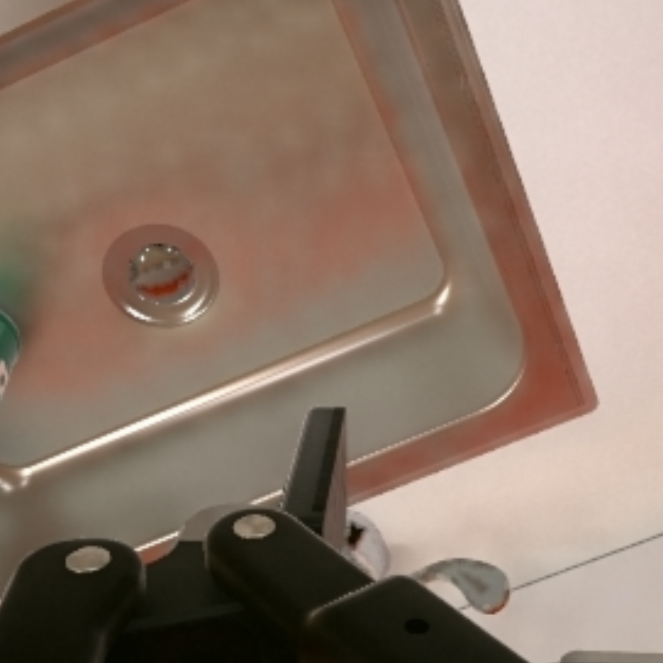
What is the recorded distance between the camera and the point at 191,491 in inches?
25.93

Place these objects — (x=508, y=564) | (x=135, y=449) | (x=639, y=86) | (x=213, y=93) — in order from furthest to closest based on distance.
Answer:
1. (x=135, y=449)
2. (x=508, y=564)
3. (x=213, y=93)
4. (x=639, y=86)

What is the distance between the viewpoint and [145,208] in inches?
25.29

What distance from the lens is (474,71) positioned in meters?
0.497

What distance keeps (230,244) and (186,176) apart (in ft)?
0.174

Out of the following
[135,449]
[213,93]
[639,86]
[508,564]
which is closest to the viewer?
[639,86]

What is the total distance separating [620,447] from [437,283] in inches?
6.58

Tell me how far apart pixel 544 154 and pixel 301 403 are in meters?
0.252

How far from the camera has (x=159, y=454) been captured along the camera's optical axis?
70.1 centimetres

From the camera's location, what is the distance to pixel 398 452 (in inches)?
24.00

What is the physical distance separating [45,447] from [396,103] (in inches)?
14.01

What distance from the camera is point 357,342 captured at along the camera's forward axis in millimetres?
689

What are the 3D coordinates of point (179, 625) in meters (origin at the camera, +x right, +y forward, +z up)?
(-0.017, 0.109, -0.033)

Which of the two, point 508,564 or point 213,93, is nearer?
point 213,93

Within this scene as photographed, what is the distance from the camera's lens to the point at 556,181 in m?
0.530

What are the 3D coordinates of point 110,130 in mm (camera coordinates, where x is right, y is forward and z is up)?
(-133, 616, 121)

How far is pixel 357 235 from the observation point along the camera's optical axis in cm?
65.5

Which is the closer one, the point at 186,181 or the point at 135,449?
the point at 186,181

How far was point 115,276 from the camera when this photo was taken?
2.197 ft

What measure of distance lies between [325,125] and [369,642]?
553mm

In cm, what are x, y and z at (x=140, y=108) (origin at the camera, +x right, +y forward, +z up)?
(-11.4, 61.0, 13.3)

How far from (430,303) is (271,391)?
129 mm

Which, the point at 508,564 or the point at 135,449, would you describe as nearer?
the point at 508,564
